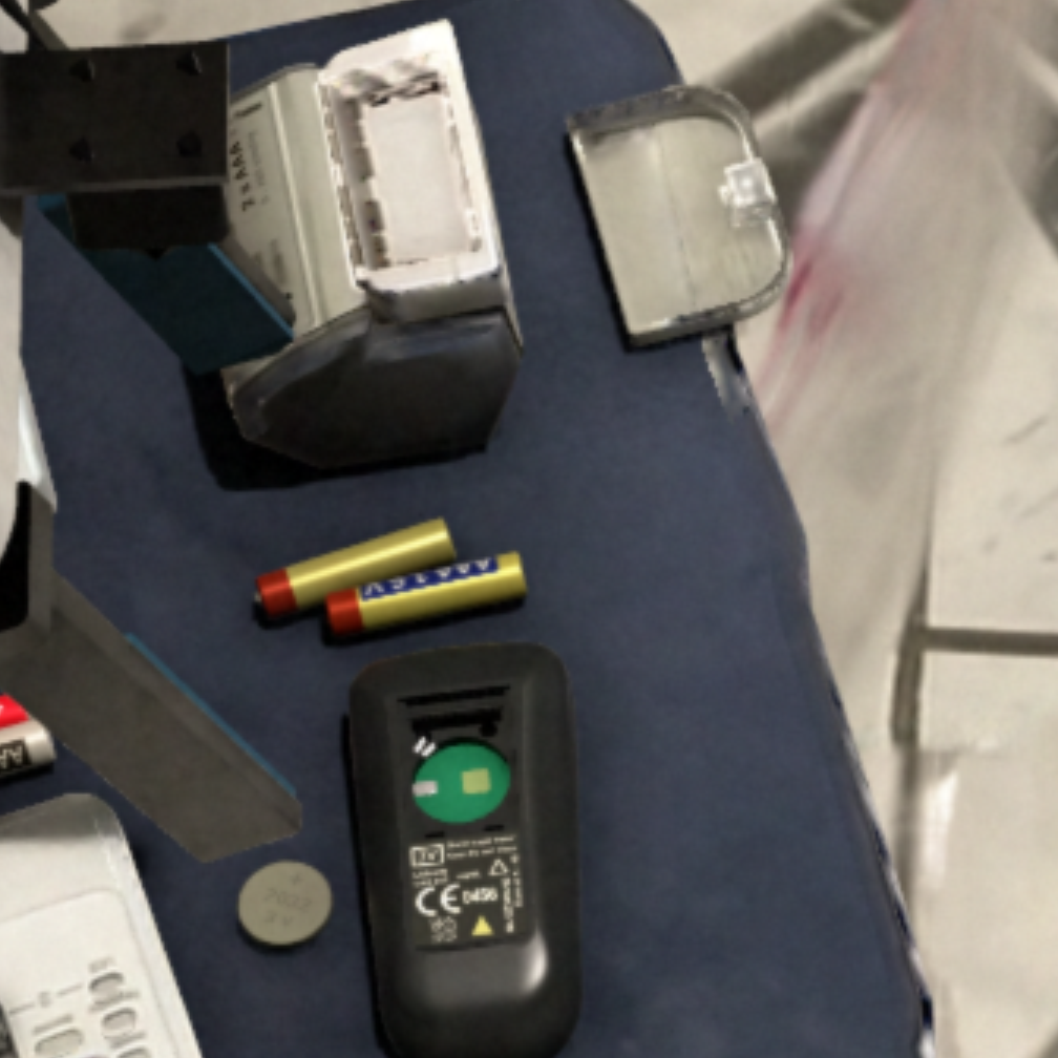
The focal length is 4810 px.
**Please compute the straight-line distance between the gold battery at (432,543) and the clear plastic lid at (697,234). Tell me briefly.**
It's about 10.0 cm.

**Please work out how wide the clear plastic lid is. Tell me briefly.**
Approximately 4.0 cm.

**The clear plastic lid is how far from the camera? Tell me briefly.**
About 107.4 cm from the camera.

